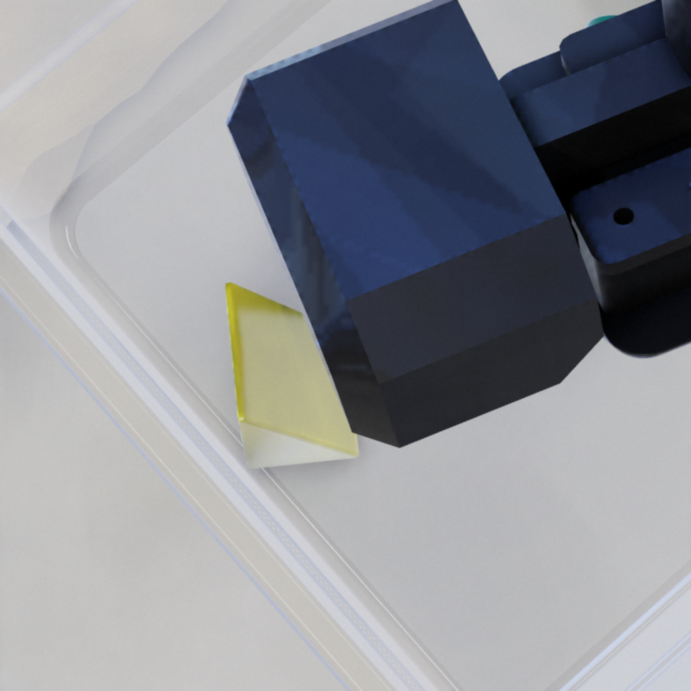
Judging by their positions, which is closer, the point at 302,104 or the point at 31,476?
the point at 302,104

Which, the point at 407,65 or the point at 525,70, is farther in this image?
the point at 525,70

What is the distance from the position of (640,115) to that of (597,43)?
19 mm

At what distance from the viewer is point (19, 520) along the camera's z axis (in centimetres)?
57.0

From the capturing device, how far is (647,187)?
369mm

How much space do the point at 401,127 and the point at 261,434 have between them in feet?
0.559

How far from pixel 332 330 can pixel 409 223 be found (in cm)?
1.9

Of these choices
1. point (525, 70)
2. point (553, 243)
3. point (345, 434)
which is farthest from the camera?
point (345, 434)

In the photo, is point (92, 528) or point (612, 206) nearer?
point (612, 206)

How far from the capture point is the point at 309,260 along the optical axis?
0.361m

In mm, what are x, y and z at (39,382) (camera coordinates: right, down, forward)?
(-70, 9, 577)

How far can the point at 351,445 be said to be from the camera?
566 mm

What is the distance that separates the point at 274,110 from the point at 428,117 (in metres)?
0.023

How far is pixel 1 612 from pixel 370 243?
9.28 inches

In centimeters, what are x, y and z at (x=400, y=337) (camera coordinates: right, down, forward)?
(0.8, -0.1, 35.4)

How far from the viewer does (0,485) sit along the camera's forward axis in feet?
1.876

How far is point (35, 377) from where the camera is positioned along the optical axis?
1.894 feet

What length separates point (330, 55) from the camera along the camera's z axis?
0.377 metres

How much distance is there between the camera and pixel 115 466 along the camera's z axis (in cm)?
57.3

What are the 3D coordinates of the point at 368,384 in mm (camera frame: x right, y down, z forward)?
(3, 5, 357)

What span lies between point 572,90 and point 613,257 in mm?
27

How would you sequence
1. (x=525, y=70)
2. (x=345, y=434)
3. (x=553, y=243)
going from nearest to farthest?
(x=553, y=243) → (x=525, y=70) → (x=345, y=434)

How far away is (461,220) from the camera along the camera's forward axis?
14.03 inches
